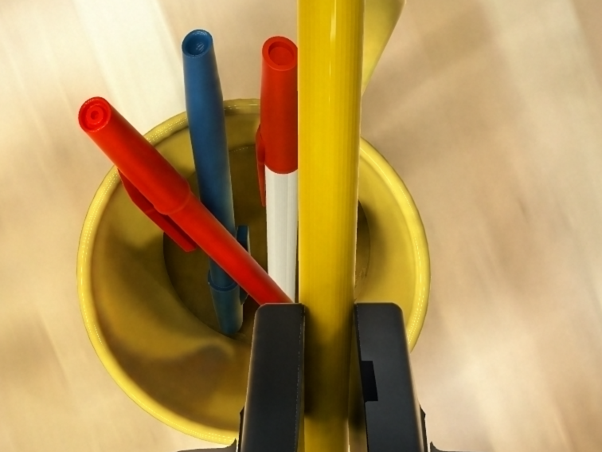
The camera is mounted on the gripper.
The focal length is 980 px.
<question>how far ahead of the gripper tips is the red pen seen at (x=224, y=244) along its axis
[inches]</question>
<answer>Approximately 4.1 inches.</answer>
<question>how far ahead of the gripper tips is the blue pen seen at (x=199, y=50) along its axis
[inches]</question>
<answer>Approximately 3.4 inches.</answer>
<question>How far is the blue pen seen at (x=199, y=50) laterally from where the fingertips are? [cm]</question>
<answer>2.5 centimetres to the left.</answer>
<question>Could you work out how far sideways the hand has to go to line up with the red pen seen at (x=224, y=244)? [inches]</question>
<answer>1.0 inches to the left.</answer>
